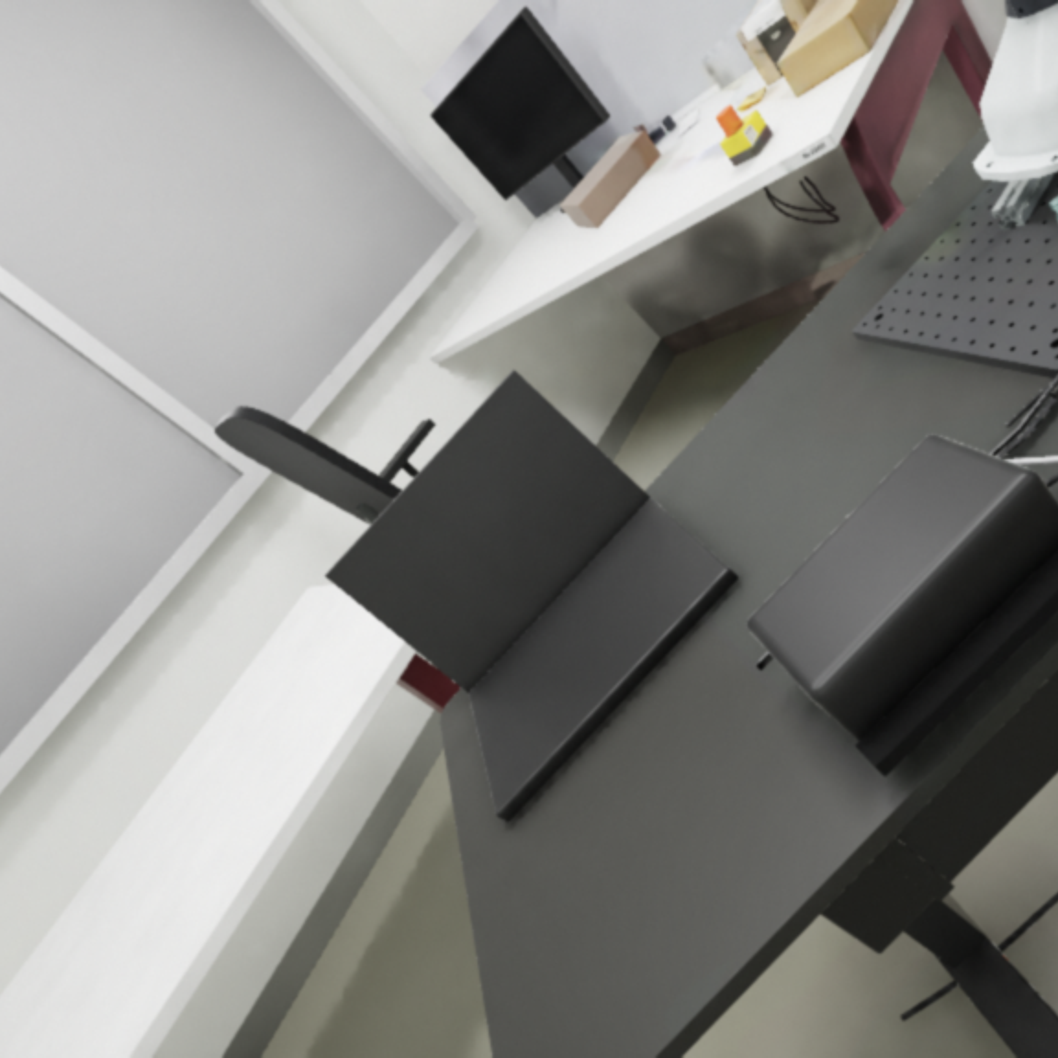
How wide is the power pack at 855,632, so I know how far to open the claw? About 0.12 m across.
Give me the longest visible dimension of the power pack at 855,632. Around 0.20 m, longest side.
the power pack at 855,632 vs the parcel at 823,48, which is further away My answer is the parcel.
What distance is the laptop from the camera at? I'd estimate 0.97 m.
